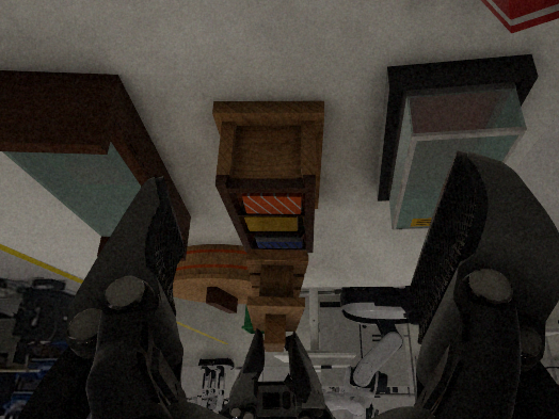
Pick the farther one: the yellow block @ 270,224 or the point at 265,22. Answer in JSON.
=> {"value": "yellow block @ 270,224"}
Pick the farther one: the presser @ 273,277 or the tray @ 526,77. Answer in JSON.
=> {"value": "presser"}
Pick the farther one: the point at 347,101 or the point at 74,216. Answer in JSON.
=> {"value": "point at 74,216"}
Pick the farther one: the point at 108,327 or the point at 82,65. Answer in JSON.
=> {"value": "point at 82,65"}
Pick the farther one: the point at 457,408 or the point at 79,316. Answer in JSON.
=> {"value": "point at 79,316"}
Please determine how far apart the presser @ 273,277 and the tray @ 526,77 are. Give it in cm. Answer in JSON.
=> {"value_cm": 18.7}
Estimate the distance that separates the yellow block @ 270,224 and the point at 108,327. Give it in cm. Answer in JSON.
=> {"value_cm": 23.5}
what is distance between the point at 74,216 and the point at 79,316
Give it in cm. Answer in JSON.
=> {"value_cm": 41.9}
